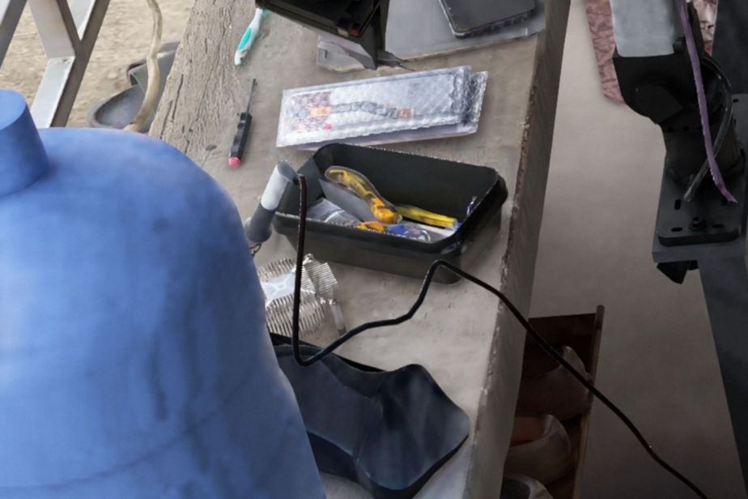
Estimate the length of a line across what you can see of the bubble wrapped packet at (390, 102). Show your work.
True span ≈ 17.5 cm
Endpoints: (279, 118), (465, 93)
Apparent span = √((465 - 279)² + (118 - 93)²) = 188 px
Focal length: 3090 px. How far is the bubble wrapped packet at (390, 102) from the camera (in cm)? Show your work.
Distance from the camera = focal length × true span / apparent span = 3090 × 17.5 / 188 = 287.6 cm
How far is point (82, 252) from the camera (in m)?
2.083
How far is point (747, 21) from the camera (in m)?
3.173
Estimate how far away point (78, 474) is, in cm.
210.4
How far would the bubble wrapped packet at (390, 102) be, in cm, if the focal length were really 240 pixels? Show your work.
Distance from the camera = focal length × true span / apparent span = 240 × 17.5 / 188 = 22.3 cm
